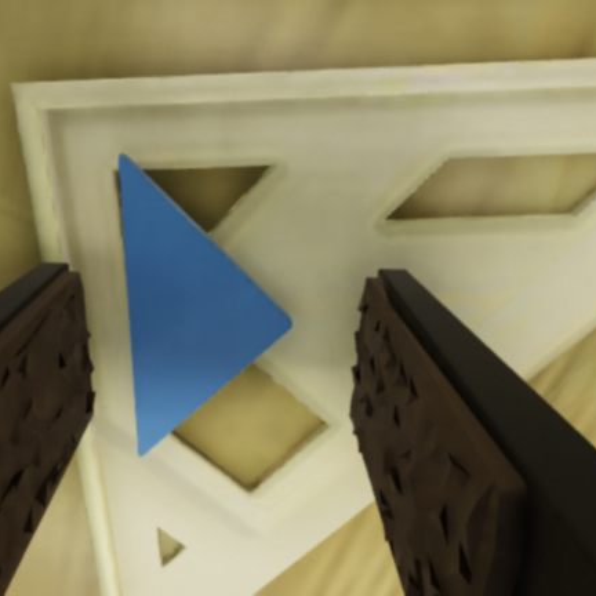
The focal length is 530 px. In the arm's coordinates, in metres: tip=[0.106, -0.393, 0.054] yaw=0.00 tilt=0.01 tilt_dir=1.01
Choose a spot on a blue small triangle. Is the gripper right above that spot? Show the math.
Blue small triangle: at (174, 279)
Spot straight below the gripper: (225, 318)
Error right in the image ≈ -0.009 m
Error up in the image ≈ 0.007 m
Image right, in the arm's axes = (cos(yaw), sin(yaw)) = (cos(0.00), sin(0.00)) = (1.000, 0.000)
Image up, in the arm's axes = (-sin(yaw), cos(yaw)) = (0.000, 1.000)
Move = error right * image right + error up * image up = -0.009 * (1.000, 0.000) + 0.007 * (0.000, 1.000) = (-0.009, 0.007) m
New position = tip + move = (0.106, -0.393) + (-0.009, 0.007) = (0.097, -0.386) m
Length of the move = sqrt((-0.009)^2 + 0.007^2) = 0.011 m
Lined up (within 0.02 m)? 0.011 < 0.02, so yes
